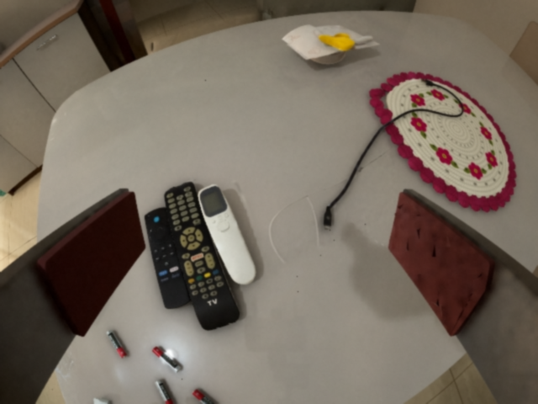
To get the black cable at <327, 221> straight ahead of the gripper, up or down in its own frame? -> down
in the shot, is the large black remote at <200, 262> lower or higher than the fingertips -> Lower.
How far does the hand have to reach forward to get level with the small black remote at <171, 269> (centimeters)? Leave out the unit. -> 17.9
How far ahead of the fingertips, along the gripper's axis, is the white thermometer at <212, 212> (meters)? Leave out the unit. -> 0.220
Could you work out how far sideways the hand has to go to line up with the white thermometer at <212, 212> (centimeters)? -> left 7.0
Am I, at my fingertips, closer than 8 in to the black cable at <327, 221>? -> No.
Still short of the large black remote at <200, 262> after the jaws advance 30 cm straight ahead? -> No.
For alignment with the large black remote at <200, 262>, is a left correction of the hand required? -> Yes.
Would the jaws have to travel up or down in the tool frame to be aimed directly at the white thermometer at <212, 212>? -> down
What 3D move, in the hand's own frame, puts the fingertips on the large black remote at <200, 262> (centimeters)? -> left 8.3, down 14.5, forward 18.4
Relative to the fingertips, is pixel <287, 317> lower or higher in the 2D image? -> Lower.
